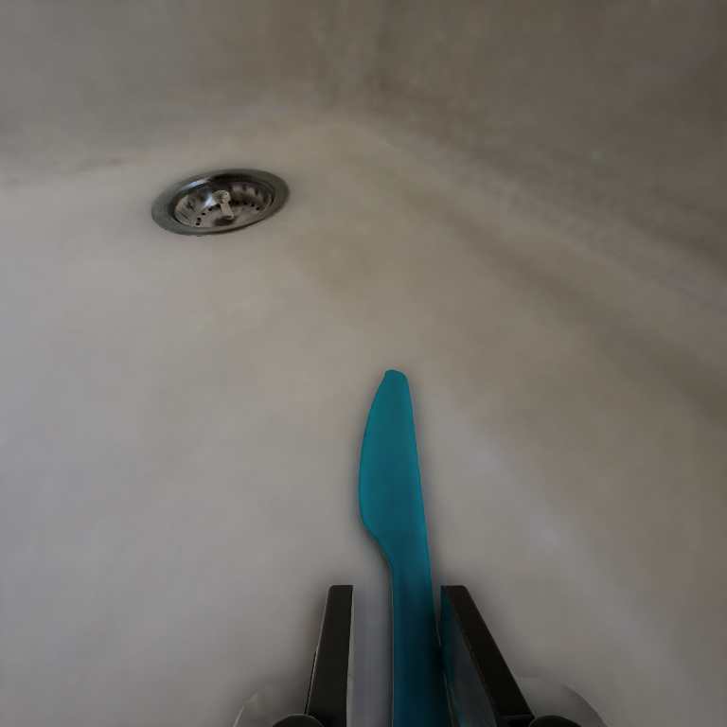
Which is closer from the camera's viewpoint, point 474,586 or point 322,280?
point 474,586

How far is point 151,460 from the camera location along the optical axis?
12.3 cm

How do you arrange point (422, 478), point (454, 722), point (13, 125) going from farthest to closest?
point (13, 125) > point (422, 478) > point (454, 722)

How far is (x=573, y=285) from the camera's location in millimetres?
180

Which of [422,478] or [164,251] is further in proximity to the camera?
[164,251]

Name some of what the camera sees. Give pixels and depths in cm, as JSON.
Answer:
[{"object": "blue table knife", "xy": [398, 513], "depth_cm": 10.6}]

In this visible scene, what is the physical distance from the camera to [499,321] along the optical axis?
164mm

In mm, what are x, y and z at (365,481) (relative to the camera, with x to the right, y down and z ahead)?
(1, 43, 113)

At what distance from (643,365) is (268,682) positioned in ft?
0.63

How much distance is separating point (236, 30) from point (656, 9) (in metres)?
0.33

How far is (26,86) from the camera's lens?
247mm

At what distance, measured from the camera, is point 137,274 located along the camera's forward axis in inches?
7.76

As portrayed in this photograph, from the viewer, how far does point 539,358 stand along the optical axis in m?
0.15

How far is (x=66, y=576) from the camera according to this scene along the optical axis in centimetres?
10.0

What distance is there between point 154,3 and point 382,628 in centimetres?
44.4

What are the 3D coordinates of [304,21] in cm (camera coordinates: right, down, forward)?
(-5.9, -34.1, 30.4)

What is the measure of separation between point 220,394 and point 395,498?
0.297 ft

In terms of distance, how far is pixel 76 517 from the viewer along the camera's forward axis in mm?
111
